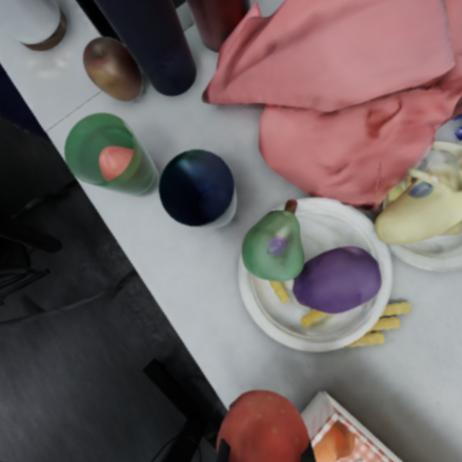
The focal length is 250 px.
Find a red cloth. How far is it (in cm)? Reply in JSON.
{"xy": [356, 75], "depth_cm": 23.1}
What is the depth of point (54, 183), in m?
1.304
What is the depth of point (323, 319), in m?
0.301
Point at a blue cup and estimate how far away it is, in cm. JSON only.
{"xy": [196, 202], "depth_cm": 31.7}
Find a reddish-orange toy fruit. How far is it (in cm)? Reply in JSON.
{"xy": [282, 435], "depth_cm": 12.4}
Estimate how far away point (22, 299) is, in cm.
125.3
